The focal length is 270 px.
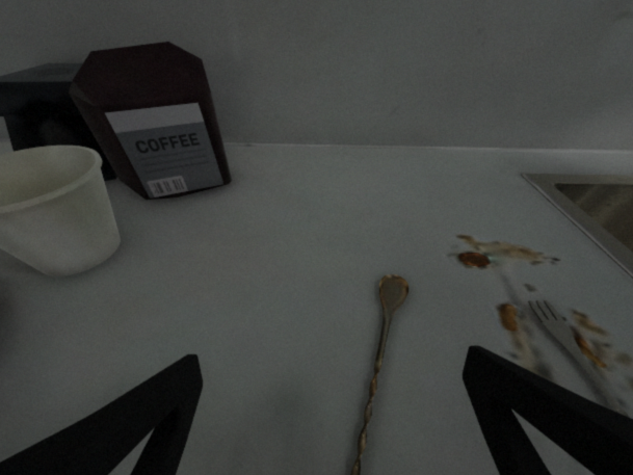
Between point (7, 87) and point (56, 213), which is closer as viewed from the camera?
point (56, 213)

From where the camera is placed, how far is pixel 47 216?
176 mm

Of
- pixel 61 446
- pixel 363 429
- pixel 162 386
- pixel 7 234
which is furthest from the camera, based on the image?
pixel 7 234

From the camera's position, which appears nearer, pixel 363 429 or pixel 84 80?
pixel 363 429

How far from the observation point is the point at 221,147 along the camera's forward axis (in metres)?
0.30

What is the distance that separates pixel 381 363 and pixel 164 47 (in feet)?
1.03

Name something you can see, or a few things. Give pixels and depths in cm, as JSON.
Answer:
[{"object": "white cup", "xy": [70, 229], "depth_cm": 19.1}, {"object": "twisted spoon fork utensil", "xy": [398, 293], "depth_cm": 20.1}]

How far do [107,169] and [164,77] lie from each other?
5.62 inches

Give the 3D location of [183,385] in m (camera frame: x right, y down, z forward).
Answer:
(-0.039, 0.044, 0.080)

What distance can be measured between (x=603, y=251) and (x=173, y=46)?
429mm

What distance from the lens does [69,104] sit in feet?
0.91

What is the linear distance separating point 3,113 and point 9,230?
19.9 centimetres

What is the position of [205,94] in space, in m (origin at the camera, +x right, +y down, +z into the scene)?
(-0.107, -0.137, 0.267)

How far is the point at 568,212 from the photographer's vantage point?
0.28m

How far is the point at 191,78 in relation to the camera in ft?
0.86

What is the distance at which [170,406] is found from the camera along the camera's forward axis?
7.3 centimetres

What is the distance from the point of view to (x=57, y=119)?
28.8cm

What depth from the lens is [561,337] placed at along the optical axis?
0.17 m
